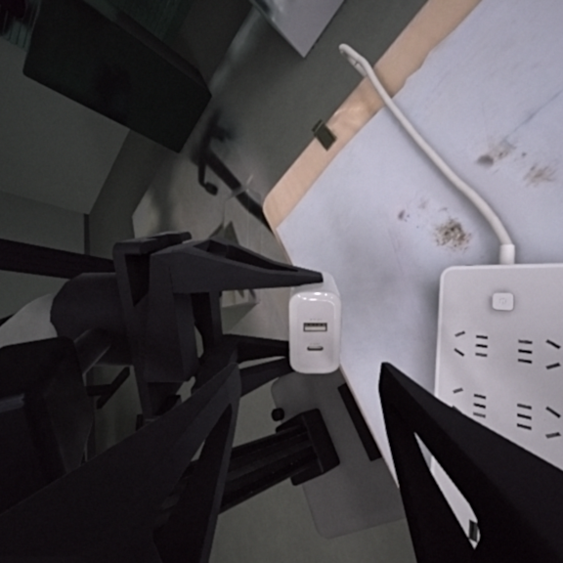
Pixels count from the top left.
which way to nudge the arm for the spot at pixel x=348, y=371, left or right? Right
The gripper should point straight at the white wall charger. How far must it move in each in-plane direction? Right by 0.8cm, up by 0.5cm
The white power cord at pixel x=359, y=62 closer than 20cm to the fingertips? No
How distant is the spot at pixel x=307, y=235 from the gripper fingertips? 28.1cm
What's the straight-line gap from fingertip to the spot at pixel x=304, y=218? 29.8cm
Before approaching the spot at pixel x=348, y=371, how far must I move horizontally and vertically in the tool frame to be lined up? Right by 4.6cm, down by 13.5cm
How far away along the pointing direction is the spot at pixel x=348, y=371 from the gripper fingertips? 15.1cm
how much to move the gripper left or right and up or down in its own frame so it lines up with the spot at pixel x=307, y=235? Right by 0.2cm, down by 2.1cm
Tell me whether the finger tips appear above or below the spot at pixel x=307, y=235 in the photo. Below
